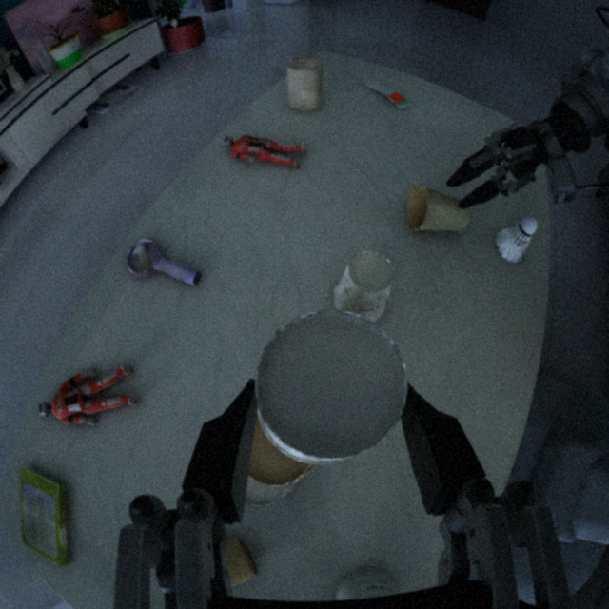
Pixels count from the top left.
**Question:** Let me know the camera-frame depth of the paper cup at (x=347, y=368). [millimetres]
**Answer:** Around 108 millimetres

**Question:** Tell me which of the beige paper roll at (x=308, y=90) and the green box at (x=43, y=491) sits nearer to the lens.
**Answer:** The green box

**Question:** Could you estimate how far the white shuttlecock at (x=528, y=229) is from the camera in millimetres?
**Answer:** Around 389 millimetres

